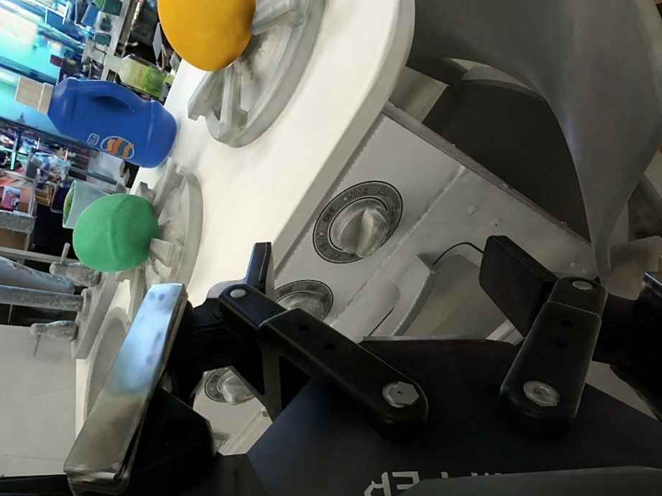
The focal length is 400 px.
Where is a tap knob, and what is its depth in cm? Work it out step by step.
Position in the image: (82, 278)
Edge pixels: (60, 259), (97, 284)
Apparent span = √((97 - 60)² + (284 - 259)²) = 45 px
Physical span ≈ 4.8 cm
Depth = focal length × physical span / apparent span = 400 × 4.8 / 45 = 42.7 cm
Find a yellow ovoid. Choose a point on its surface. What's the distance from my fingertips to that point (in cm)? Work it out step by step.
Where the fingertips would meet: at (372, 246), depth ≈ 16.9 cm
Yellow ovoid: at (218, 25), depth ≈ 22.0 cm
Forward = object depth - fingertip depth = 22.0 - 16.9 = 5.1 cm
Right of the fingertips ≈ -7.5 cm
Down from the fingertips ≈ -12.5 cm
Distance = √(forward² + right² + down²) = √(5.1² + (-7.5)² + (-12.5)²) = 15.4 cm
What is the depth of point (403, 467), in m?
0.066
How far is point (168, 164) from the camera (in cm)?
30.9
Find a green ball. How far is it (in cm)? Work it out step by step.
Position in the image: (112, 246)
Edge pixels: (115, 193), (115, 271)
Apparent span = 271 - 193 = 78 px
Physical span ≈ 5.9 cm
Depth = focal length × physical span / apparent span = 400 × 5.9 / 78 = 30.3 cm
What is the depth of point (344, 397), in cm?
7.6
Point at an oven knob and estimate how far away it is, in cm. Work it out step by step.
Position in the image: (364, 238)
Edge pixels: (342, 249), (383, 207)
Apparent span = √((383 - 342)² + (249 - 207)²) = 59 px
Physical span ≈ 3.3 cm
Depth = focal length × physical span / apparent span = 400 × 3.3 / 59 = 22.4 cm
